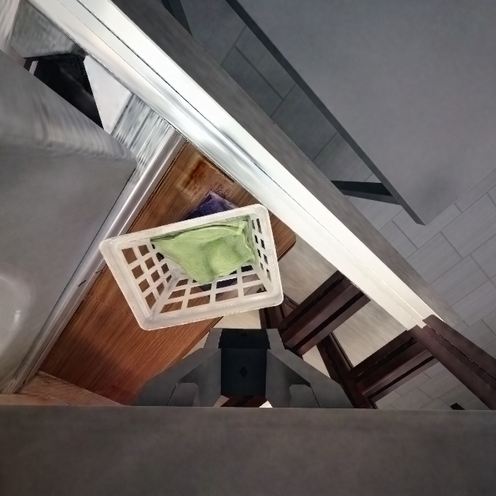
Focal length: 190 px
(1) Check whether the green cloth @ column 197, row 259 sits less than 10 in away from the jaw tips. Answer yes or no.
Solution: yes
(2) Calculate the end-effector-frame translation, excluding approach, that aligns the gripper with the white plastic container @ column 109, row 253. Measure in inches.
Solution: 4.7 in left / 1.3 in up
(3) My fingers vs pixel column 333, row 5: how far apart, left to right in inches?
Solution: 4.8 in right
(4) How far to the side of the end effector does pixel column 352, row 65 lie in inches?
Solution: 6.4 in right
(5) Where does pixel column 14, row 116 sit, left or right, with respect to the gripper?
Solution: left
